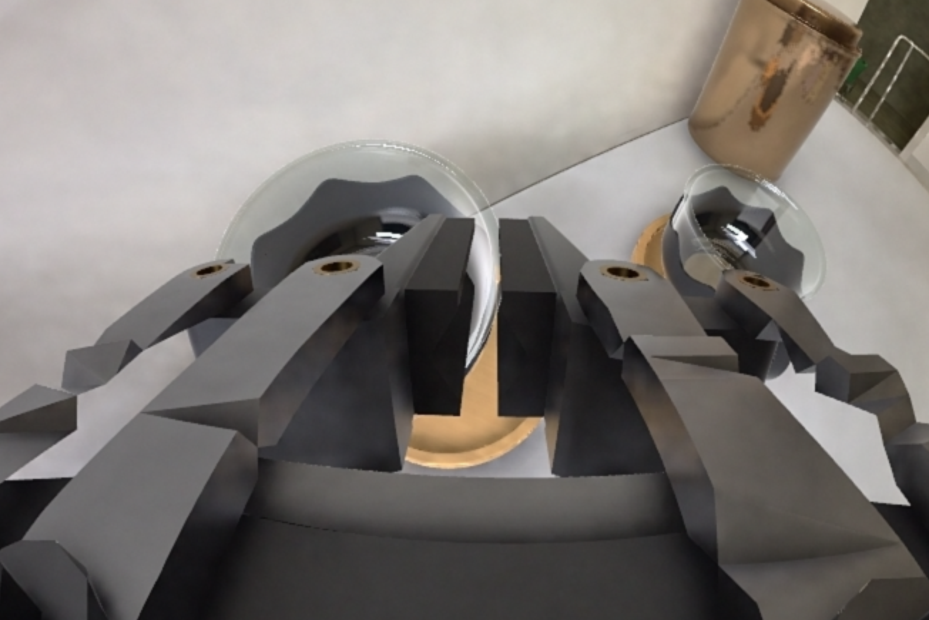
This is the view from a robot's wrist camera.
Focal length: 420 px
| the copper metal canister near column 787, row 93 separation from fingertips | 23.6 cm |
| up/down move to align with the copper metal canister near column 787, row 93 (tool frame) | 8.2 cm up |
